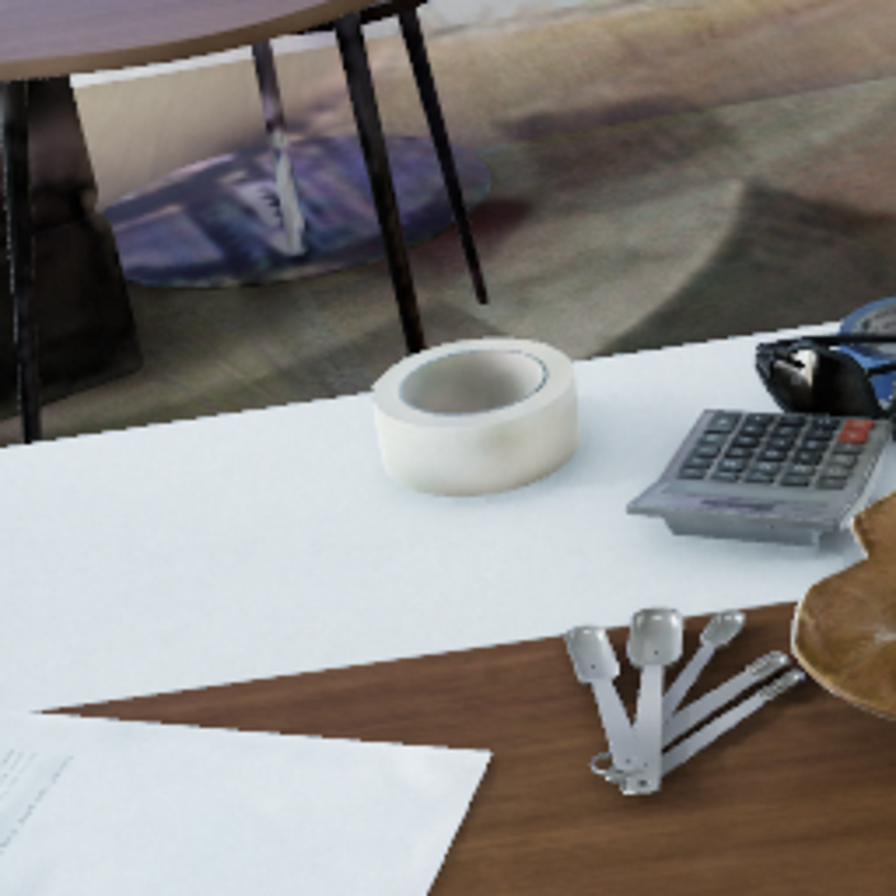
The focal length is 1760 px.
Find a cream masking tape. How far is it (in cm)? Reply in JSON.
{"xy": [446, 432], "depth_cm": 92.0}
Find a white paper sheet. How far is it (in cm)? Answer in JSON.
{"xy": [8, 852], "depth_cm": 74.1}
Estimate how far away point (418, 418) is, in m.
0.93
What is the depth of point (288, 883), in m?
0.70
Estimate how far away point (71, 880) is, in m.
0.72
